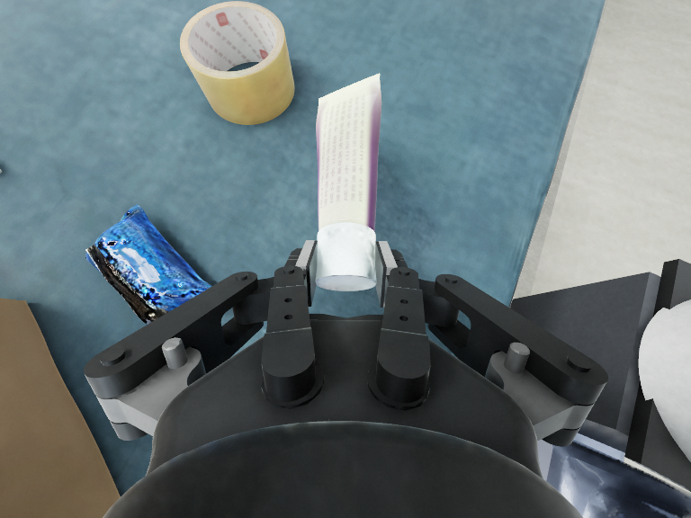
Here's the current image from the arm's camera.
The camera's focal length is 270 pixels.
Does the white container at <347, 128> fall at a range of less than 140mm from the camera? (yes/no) no
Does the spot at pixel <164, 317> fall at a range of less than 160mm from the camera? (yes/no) yes
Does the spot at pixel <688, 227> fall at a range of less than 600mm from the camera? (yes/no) no
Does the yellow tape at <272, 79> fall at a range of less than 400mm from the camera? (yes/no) yes
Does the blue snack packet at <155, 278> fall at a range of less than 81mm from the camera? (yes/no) no
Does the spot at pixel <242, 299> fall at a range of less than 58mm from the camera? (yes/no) no
